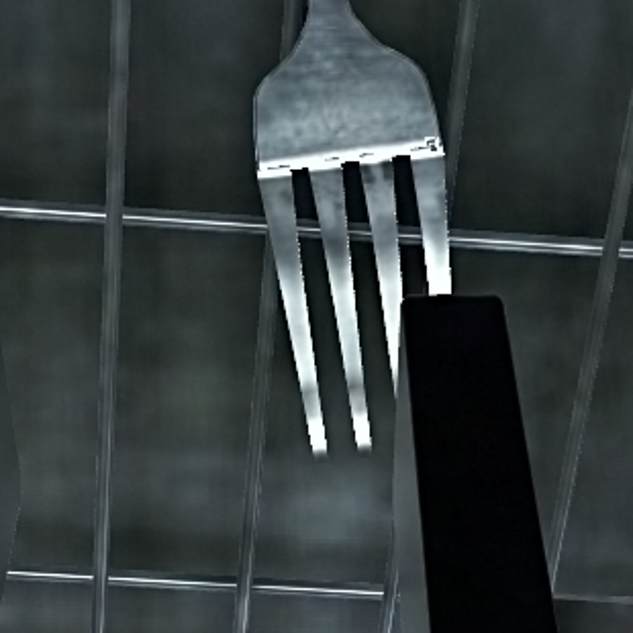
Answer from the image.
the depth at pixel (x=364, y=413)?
27.2 centimetres
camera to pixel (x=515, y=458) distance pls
10.1 centimetres
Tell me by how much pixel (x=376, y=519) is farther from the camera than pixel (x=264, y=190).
6.3 centimetres
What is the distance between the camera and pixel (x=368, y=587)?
30.6 centimetres
